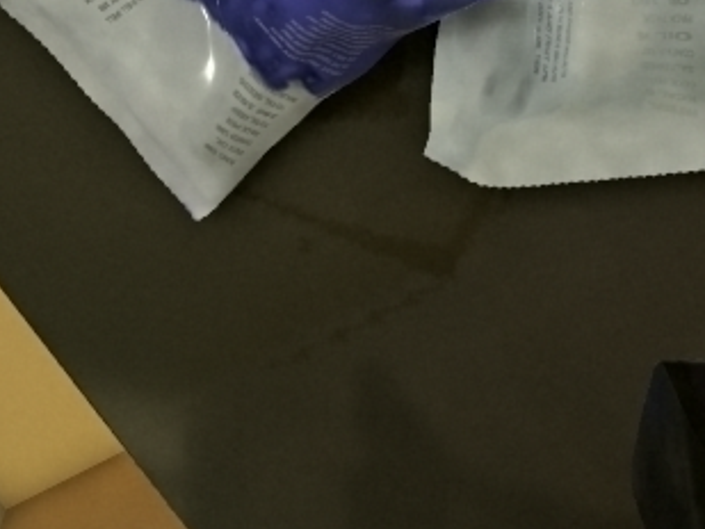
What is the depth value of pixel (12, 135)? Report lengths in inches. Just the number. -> 10
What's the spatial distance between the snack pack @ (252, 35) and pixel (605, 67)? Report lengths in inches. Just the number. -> 3
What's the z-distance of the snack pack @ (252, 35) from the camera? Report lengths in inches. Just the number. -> 9
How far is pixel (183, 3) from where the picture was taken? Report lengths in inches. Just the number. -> 9
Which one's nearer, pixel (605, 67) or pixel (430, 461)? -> pixel (605, 67)
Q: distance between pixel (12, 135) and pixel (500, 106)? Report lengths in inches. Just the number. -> 5
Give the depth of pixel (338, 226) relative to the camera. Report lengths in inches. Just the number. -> 10
